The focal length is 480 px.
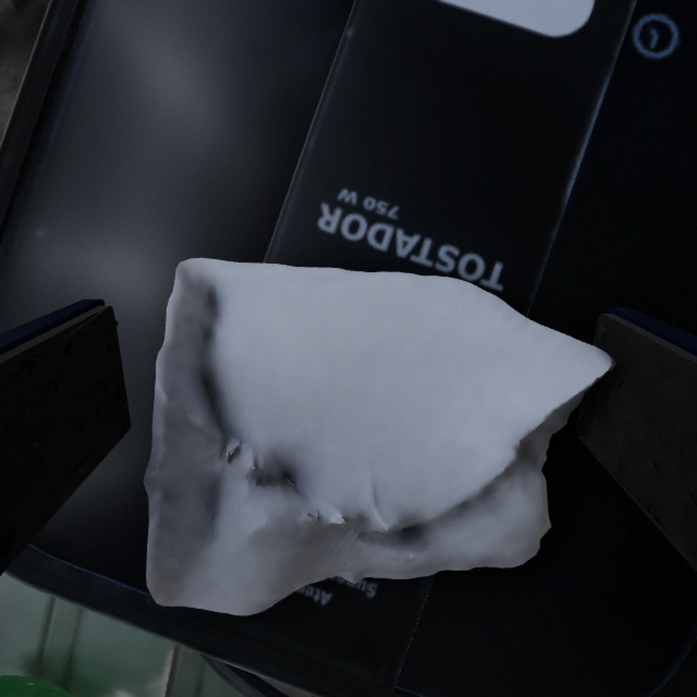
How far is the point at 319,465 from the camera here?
9.0cm

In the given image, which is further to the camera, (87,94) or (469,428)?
(87,94)

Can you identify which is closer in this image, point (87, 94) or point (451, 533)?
point (451, 533)

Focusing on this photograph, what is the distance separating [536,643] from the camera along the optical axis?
0.112 metres

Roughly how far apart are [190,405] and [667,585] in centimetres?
11.5

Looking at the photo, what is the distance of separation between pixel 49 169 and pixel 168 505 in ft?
0.290

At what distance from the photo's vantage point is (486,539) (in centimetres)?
9.3

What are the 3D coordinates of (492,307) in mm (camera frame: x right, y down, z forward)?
(27, -7, 88)

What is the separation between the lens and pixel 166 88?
115 millimetres

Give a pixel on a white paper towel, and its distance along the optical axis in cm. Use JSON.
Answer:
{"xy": [320, 461], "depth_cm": 9.0}

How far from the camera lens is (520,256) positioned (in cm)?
11.0

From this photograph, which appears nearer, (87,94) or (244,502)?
(244,502)

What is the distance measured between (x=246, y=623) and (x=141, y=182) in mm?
108

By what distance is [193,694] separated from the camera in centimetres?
18.8

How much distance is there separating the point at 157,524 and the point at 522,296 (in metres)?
0.088

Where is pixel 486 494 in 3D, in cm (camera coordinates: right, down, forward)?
(2.6, 2.8, 9.1)

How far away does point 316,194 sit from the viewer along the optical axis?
0.112 meters

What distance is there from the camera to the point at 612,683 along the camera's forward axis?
0.112 m
